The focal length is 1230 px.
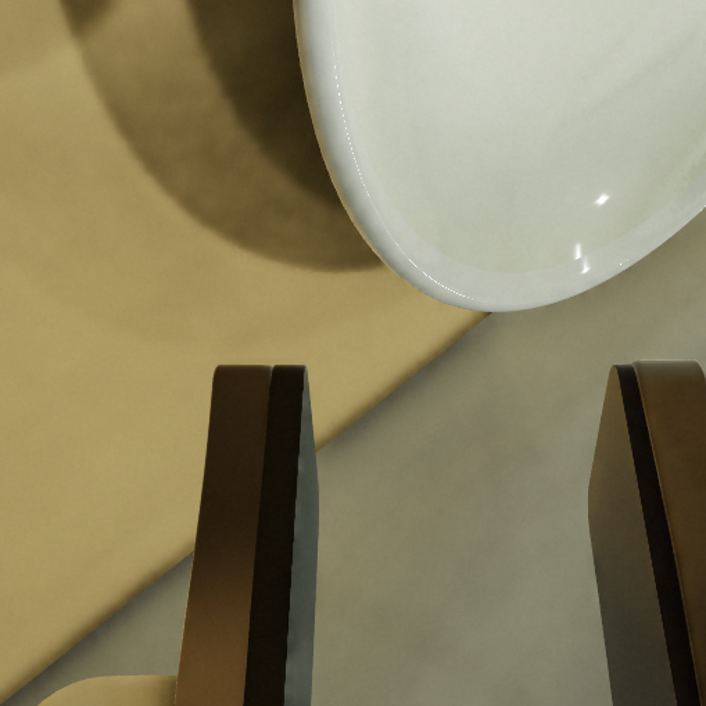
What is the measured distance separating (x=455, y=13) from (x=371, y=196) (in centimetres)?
4.4

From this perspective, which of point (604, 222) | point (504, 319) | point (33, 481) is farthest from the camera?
point (504, 319)

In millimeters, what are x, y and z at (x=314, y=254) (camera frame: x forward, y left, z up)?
(214, 7, 17)

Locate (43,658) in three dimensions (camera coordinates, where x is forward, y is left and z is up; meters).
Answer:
(0.221, 0.054, -0.053)

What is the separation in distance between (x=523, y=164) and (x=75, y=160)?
0.295 feet

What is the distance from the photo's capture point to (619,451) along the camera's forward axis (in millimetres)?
97

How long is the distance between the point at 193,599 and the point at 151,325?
113 millimetres

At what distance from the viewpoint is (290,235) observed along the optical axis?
0.206 m

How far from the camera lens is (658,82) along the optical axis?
9.72 inches

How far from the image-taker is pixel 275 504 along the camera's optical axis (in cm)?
8.8

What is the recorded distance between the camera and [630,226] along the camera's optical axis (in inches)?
9.66

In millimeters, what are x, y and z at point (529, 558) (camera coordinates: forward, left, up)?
(236, -34, -39)

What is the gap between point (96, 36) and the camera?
153 millimetres

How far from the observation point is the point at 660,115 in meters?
0.250

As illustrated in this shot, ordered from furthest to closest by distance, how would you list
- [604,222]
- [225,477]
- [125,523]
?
1. [604,222]
2. [125,523]
3. [225,477]

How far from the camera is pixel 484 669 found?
22.1 centimetres

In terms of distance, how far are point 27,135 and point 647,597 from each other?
0.101m

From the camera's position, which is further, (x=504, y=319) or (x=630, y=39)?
(x=504, y=319)

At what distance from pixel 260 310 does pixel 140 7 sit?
0.221 feet

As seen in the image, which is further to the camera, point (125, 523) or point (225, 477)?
point (125, 523)

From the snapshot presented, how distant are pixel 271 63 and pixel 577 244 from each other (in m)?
0.081

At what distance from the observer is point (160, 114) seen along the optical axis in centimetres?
16.9

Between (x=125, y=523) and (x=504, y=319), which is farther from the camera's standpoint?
(x=504, y=319)
